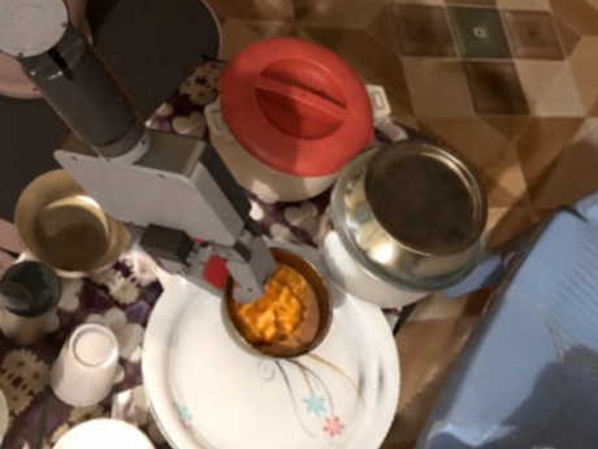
| the round metal lid at column 443, row 197 depth from viewpoint | 1.041 m |
| dist the red lid at column 276, row 91 to the round metal lid at column 443, row 197 | 0.231 m |
| true distance the surface at column 580, row 210 to the surface at column 263, row 245 | 0.601 m |
| estimated 3D distance, the surface at column 225, row 160 to the surface at column 372, row 201 | 0.211 m |
| the surface at column 263, row 245 camera range | 0.889 m |
| the red lid at column 276, row 91 distance from lens | 1.081 m |
| the surface at column 372, row 201 z-depth | 1.003 m |
